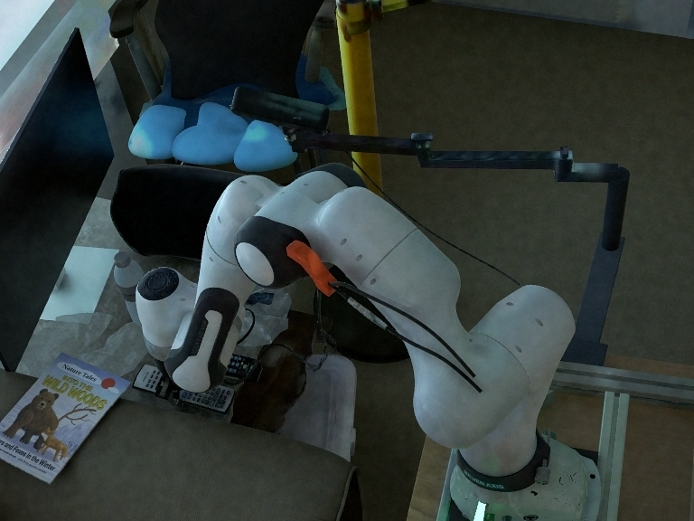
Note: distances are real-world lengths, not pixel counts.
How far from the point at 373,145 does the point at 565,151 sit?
31.9 cm

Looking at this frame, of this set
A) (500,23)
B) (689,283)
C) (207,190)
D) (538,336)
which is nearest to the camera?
(538,336)

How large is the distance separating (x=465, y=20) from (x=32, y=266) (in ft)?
6.44

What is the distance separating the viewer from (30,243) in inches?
78.98

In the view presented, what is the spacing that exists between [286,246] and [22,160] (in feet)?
2.39

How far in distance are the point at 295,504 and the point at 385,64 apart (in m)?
1.99

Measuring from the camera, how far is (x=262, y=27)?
2514 mm

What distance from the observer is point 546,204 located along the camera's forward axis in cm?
302.9

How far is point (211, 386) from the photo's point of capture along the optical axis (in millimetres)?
1760

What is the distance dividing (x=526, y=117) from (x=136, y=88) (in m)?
1.14

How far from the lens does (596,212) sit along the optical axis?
2.99m

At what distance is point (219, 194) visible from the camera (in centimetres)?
216.3

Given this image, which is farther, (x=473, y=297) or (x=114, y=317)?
(x=473, y=297)

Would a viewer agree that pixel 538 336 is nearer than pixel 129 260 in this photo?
Yes

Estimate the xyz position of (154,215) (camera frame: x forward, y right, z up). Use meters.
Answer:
(2.190, -0.384, 0.090)

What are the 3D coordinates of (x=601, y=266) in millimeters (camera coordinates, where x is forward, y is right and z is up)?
(1969, 458, -11)

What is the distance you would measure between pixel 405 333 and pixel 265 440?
55.2 cm

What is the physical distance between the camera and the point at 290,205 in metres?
1.45

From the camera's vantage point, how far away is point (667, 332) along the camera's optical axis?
2.73 m

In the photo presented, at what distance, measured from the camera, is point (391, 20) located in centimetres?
358.5

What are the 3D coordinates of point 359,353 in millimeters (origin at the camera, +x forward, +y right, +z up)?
(2752, 31, -233)

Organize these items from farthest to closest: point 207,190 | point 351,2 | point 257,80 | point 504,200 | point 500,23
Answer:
point 500,23
point 504,200
point 257,80
point 207,190
point 351,2

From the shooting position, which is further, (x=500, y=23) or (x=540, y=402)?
(x=500, y=23)
